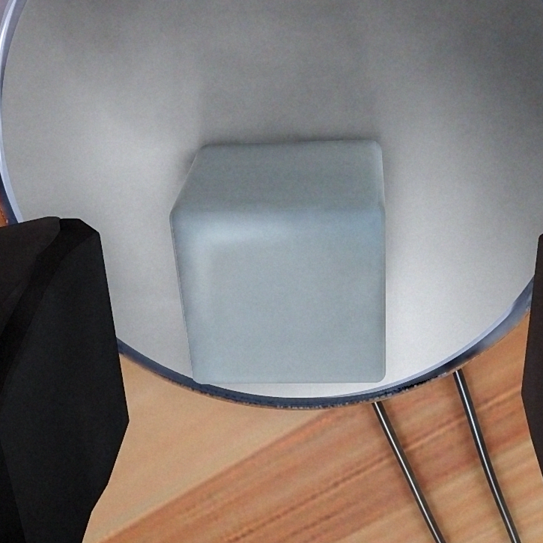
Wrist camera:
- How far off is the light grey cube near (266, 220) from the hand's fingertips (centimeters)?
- Something like 1.4 centimeters.
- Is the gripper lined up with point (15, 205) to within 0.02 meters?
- No.
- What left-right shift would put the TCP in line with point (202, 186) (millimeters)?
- About 15 millimeters to the left.
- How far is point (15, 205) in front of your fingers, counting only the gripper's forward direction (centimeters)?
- About 3.3 centimeters, forward only.
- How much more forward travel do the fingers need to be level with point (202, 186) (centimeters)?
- About 1.6 centimeters.
